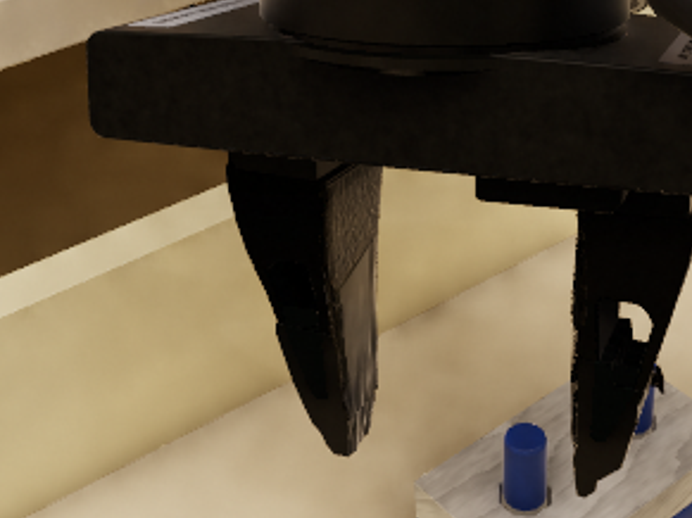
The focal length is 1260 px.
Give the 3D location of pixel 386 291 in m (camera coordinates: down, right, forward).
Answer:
(0.009, 0.011, 0.345)

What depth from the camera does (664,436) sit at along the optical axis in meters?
0.272

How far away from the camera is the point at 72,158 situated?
1.662 ft

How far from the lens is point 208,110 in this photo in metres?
0.189

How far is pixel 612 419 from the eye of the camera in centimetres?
20.4

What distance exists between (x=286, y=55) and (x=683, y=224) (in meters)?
0.062

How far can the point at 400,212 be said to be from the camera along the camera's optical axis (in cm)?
33.3

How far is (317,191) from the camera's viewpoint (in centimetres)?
20.0

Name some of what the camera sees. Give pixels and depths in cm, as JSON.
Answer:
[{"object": "small blue cylinder", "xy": [517, 457], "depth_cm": 25.0}]

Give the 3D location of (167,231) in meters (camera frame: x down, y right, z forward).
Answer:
(-0.006, -0.042, 0.298)

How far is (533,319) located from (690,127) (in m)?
0.193

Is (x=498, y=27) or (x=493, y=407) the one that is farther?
(x=493, y=407)

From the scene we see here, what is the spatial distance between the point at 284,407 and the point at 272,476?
24 mm

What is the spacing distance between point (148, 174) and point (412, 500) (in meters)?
0.229

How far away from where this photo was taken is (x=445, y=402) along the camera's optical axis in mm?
329

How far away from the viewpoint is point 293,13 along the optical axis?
0.177 meters

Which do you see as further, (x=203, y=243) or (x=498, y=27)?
(x=203, y=243)
